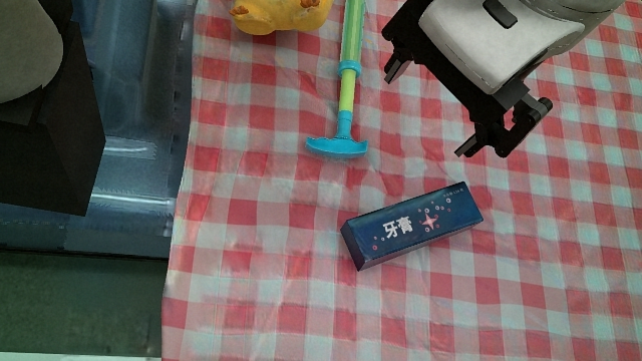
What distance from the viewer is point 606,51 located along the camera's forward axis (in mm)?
887

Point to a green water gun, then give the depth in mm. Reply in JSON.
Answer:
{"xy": [350, 34], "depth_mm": 746}

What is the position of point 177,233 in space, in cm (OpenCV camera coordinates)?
(-15.7, 5.7, 62.6)

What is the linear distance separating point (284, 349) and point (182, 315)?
0.372 feet

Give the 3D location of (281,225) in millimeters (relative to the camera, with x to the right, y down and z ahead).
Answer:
(-45, 51, 658)

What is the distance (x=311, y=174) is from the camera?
0.69 meters

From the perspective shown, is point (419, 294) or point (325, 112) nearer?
point (419, 294)

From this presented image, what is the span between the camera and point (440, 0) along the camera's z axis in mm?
332

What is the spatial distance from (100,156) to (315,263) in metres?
0.51

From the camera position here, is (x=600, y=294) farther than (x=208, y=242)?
Yes

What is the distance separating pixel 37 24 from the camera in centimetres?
58.9

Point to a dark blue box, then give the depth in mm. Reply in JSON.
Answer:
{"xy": [411, 232], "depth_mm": 653}

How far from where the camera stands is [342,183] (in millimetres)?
696

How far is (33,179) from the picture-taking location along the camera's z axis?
806 millimetres

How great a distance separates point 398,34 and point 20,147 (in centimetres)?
53.7

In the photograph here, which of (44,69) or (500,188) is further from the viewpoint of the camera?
(500,188)

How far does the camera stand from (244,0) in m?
0.69

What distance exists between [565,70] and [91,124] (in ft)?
2.34

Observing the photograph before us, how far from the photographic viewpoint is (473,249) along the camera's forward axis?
70.8cm
